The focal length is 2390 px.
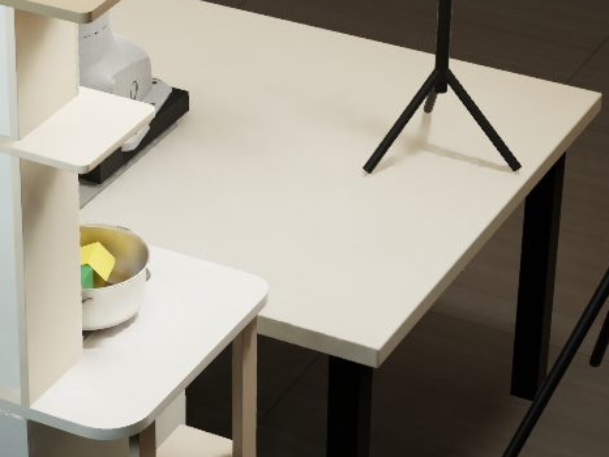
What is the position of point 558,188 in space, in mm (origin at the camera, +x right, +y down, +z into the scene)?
(313, -49, 2956)

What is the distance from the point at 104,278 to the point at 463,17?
6.393 ft

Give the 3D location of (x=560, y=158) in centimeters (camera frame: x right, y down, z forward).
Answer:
(31.1, -8.5, 293.0)

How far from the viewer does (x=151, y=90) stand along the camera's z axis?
2.812 meters

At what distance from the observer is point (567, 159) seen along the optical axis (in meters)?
3.658

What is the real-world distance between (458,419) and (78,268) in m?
1.042

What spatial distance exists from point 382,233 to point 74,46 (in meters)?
0.678

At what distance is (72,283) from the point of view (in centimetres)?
211.9

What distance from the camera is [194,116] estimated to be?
2841 mm

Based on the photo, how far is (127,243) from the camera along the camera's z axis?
2.262 metres

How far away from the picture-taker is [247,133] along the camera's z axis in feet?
9.209

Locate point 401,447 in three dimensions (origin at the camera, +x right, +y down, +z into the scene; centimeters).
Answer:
(12.1, 27.5, 300.8)

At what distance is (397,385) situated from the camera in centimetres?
312.6

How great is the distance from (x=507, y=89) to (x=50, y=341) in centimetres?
97.4

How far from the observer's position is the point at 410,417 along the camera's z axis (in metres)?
3.065

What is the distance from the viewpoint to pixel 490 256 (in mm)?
3410
